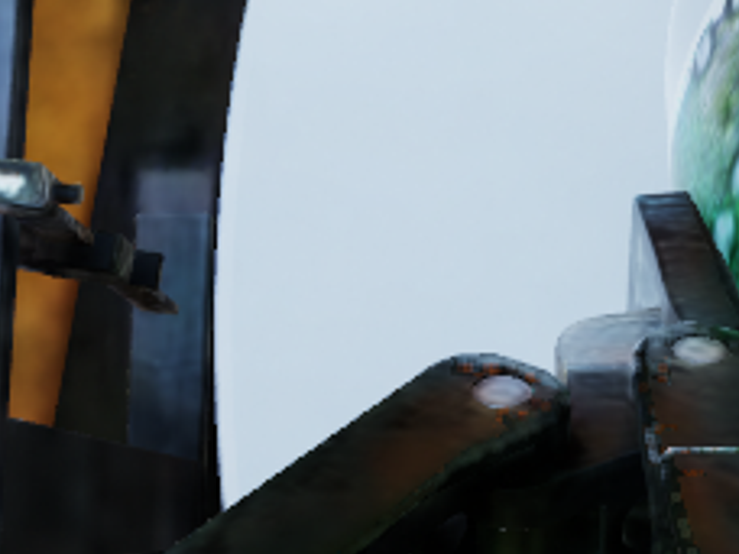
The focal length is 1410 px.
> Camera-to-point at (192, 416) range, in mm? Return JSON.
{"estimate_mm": 1291}
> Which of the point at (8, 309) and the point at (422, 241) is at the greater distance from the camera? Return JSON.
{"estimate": "point at (8, 309)"}
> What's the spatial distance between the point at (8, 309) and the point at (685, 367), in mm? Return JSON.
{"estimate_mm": 386}
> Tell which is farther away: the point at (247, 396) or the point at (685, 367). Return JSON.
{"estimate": "point at (247, 396)"}
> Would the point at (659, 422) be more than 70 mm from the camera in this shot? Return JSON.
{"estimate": true}
